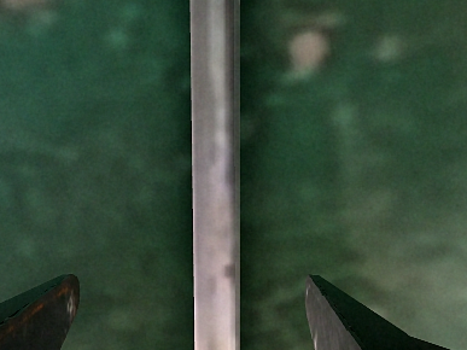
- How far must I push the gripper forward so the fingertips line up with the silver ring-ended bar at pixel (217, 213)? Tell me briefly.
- Roughly 0.7 inches ahead of the tips.
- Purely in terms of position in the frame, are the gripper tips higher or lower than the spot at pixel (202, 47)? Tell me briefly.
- In the frame, the gripper tips appear lower than the spot at pixel (202, 47).
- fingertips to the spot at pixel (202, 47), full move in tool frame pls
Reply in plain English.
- 0.1 inches to the right, 1.8 inches up and 0.9 inches forward, gripper frame.
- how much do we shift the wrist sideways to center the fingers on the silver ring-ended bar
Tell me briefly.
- Just about 0.2 inches to the right.
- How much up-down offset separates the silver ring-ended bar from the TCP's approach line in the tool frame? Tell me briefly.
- 0.4 inches up relative to the gripper axis.
